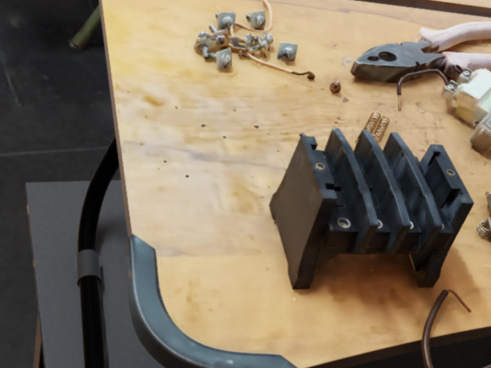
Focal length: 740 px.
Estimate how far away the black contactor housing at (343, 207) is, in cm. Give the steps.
Actual size: about 10.6 cm
Edges: (269, 209), (472, 206)
Size in pixels = sqrt((472 - 269)^2 + (209 - 206)^2) = 203 px
Distance from the camera = focal length * actual size / size in pixels = 740 * 10.6 / 203 = 38.6 cm
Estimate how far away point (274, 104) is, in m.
0.482
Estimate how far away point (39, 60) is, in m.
1.562
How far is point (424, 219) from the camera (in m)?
0.361
